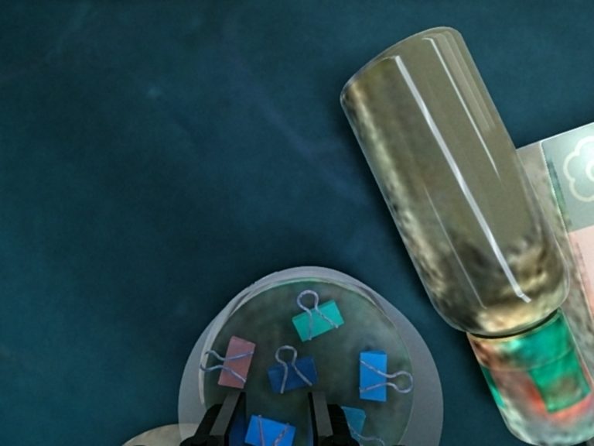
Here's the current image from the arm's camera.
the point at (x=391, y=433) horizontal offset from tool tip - 0.049m to the right
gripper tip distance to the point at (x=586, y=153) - 0.180m
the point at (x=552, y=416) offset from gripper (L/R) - 0.116m to the right
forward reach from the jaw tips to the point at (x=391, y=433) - 0.007m
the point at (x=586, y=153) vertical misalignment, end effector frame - 0.112m up
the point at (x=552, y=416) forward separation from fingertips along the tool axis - 0.006m
